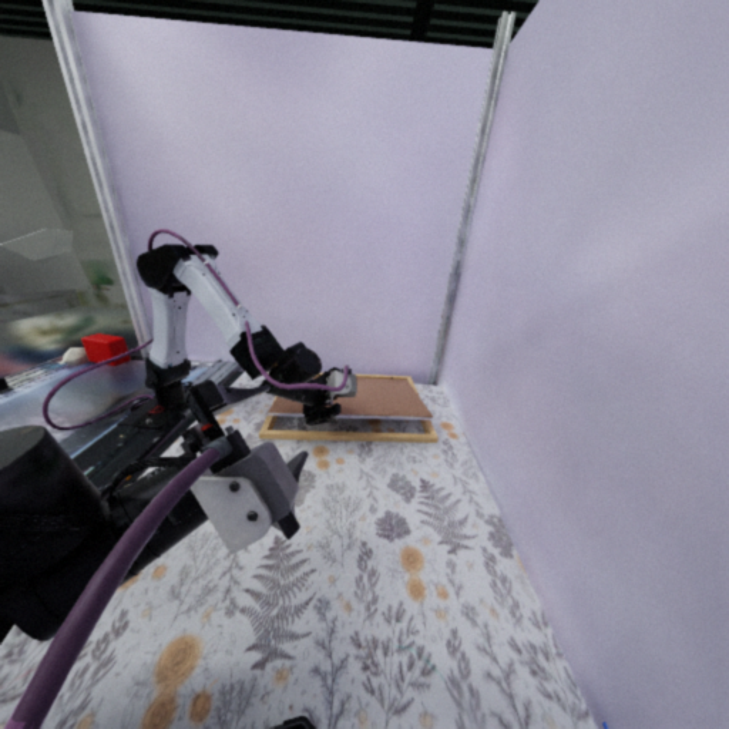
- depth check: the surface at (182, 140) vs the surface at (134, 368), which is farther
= surface at (134, 368)
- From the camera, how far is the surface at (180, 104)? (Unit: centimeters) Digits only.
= 73.0
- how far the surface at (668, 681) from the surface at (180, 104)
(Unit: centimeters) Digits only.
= 132.4
